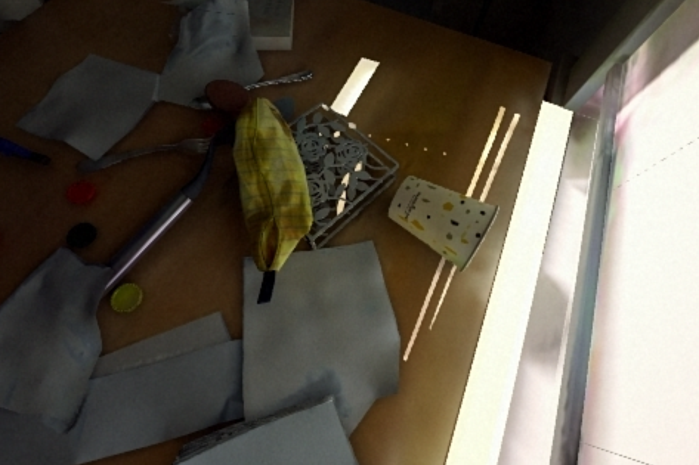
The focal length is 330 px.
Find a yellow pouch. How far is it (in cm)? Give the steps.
Position in the image: (259, 157)
Edge pixels: (257, 97), (285, 259)
Apparent size = √((285 − 257)² + (259 − 97)²) = 164 px
Physical size ≈ 19.2 cm
Distance from the camera = focal length × physical size / apparent size = 330 × 19.2 / 164 = 38.6 cm
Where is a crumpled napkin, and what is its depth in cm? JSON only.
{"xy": [6, 371], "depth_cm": 33.9}
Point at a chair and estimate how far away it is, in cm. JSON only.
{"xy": [439, 6], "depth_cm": 104.0}
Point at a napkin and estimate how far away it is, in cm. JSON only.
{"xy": [116, 102], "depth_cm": 50.7}
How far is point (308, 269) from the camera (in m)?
0.400
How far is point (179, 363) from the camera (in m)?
0.354
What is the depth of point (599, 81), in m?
0.516
